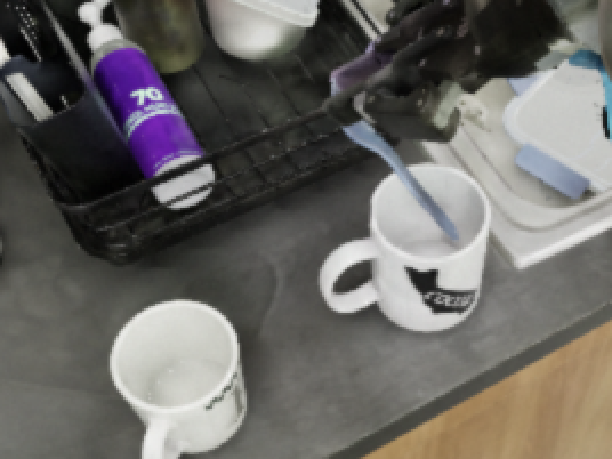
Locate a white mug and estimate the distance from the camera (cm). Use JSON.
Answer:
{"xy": [172, 377], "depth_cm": 75.7}

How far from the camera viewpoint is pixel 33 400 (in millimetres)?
770

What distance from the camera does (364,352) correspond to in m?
0.77

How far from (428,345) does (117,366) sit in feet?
0.76

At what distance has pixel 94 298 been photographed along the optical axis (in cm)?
81.5

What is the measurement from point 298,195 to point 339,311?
0.448ft

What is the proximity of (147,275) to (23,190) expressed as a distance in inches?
5.46

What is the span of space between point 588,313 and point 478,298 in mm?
88

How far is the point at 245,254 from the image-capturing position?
2.714 feet

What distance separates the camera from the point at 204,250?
83.3cm

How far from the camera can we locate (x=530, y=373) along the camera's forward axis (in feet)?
2.90

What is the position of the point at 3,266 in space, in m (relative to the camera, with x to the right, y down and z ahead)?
(-0.237, 0.030, 0.838)

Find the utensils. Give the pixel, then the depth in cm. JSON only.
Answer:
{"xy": [371, 135], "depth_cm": 66.8}

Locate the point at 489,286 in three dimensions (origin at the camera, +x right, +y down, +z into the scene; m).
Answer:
(0.147, 0.046, 0.792)

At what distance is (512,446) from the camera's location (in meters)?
1.04

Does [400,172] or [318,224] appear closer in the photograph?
[400,172]

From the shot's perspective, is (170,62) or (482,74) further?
(170,62)

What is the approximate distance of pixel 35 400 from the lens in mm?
769
